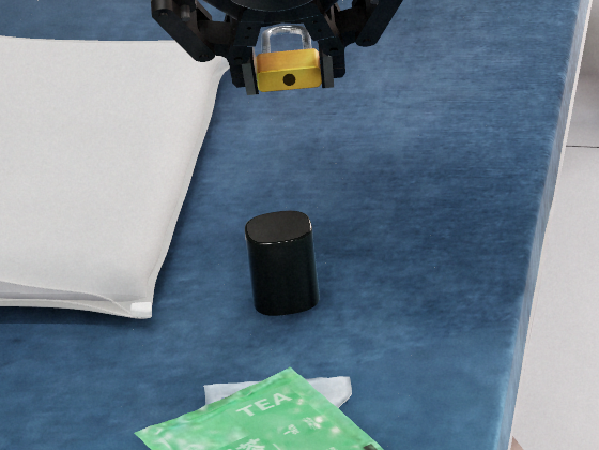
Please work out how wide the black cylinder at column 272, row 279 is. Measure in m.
0.04 m
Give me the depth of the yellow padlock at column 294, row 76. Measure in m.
1.32 m
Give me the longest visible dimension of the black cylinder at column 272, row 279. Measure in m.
0.06 m
